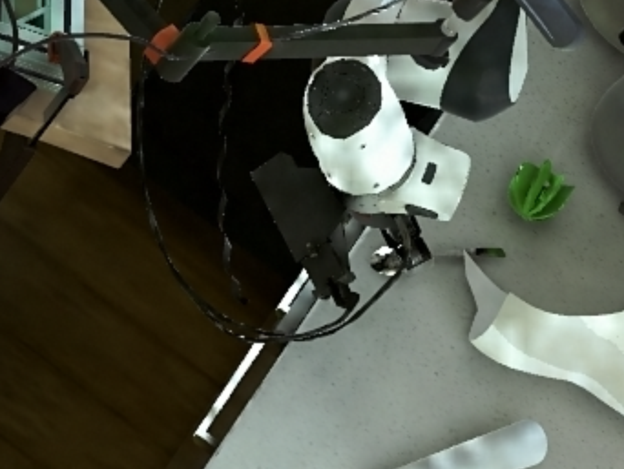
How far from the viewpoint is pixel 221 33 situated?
3877 mm

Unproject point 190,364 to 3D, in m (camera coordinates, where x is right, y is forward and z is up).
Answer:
(-0.144, 5.542, -0.154)

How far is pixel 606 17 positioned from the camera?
4.776 m

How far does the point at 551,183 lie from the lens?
4571 mm

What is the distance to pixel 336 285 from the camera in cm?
424.1

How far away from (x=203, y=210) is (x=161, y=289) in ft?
0.461

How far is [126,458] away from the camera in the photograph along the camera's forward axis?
17.746 feet

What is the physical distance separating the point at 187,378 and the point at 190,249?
0.650ft

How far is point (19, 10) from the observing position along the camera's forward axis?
4674 millimetres

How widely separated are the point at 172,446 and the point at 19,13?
0.921 metres

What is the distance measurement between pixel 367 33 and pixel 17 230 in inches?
64.28

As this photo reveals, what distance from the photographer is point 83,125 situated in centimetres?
462.6

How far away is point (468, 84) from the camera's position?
13.556ft

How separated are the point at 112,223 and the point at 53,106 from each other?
3.394 ft

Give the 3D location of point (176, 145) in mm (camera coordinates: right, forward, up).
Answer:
(-161, 5531, 106)

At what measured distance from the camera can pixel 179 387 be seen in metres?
5.512

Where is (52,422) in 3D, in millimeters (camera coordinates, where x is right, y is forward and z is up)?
(-300, 5387, -217)
